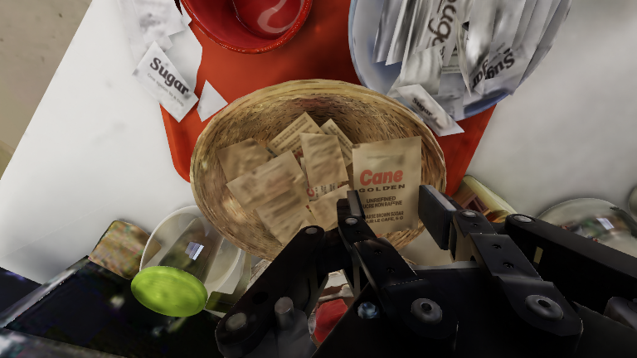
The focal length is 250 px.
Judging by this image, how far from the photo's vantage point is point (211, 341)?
1.519 ft

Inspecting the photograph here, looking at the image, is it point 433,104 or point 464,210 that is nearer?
point 464,210

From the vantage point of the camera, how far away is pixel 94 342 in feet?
1.138

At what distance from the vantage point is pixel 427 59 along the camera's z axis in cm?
19.2

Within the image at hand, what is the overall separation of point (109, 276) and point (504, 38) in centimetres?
57.8

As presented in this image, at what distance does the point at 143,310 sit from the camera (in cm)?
41.0

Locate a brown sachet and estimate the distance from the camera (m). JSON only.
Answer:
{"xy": [248, 191], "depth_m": 0.259}

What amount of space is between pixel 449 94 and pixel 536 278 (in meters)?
0.210

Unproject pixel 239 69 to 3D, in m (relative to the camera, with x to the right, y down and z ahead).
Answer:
(-0.083, -0.115, 0.262)

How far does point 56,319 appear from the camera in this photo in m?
0.332

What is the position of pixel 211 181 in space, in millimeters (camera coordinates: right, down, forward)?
(-110, 2, 260)

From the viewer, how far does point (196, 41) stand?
0.249m

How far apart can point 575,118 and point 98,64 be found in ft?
1.724

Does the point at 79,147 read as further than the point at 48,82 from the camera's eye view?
No

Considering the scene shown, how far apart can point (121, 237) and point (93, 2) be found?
0.940 feet

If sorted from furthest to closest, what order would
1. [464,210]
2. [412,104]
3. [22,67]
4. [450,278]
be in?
1. [22,67]
2. [412,104]
3. [464,210]
4. [450,278]

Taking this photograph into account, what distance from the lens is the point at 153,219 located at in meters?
0.378

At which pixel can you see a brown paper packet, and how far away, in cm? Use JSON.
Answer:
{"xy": [401, 171], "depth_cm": 14.8}

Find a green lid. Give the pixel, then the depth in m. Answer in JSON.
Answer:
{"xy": [182, 299], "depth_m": 0.285}

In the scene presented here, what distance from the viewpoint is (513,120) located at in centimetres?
28.4
